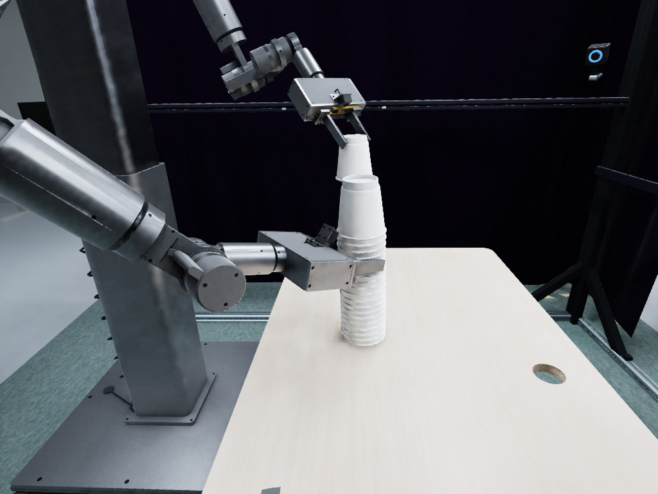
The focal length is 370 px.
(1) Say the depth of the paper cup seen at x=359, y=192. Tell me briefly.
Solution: 59.1 cm or so.
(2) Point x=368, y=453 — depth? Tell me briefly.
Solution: The camera is 49.2 cm from point x=368, y=453.
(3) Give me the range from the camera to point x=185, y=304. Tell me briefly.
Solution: Somewhere near 94.1 cm.
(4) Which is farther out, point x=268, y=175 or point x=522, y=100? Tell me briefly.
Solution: point x=268, y=175
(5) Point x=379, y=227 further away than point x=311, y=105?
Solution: Nope.
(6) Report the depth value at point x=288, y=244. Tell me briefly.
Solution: About 57.4 cm from the camera.
